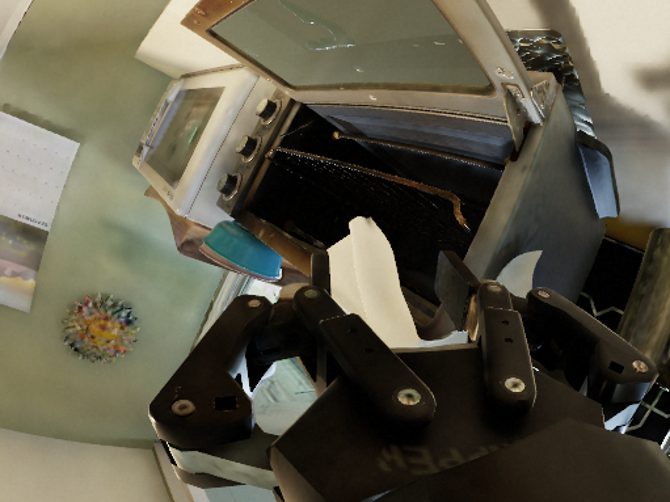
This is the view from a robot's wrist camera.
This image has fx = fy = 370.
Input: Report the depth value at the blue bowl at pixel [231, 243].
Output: 43.4 centimeters
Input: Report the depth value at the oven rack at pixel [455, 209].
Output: 23.6 centimeters
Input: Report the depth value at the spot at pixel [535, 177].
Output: 22.6 centimeters
